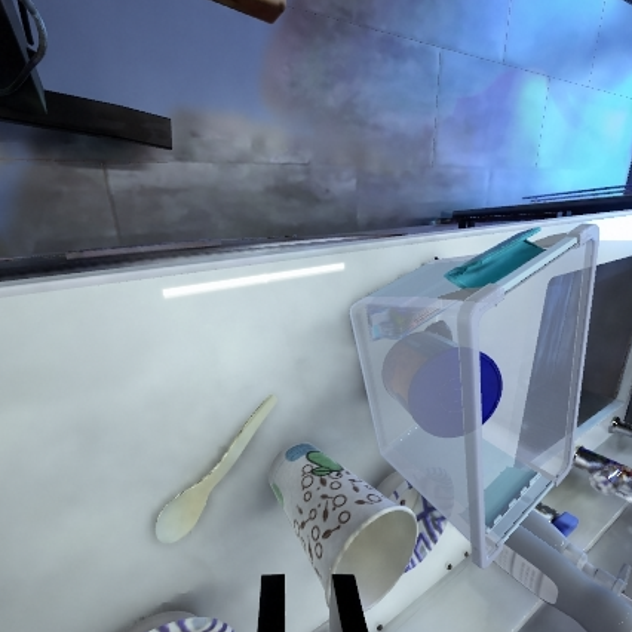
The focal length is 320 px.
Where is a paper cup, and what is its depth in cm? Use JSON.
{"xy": [383, 546], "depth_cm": 26.9}
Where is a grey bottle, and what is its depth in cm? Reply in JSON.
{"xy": [525, 567], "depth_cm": 50.7}
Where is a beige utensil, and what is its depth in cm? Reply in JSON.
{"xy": [181, 522], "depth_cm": 27.4}
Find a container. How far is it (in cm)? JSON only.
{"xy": [420, 404], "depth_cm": 27.2}
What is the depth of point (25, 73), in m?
0.48
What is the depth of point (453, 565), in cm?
57.5
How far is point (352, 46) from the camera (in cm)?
116.6
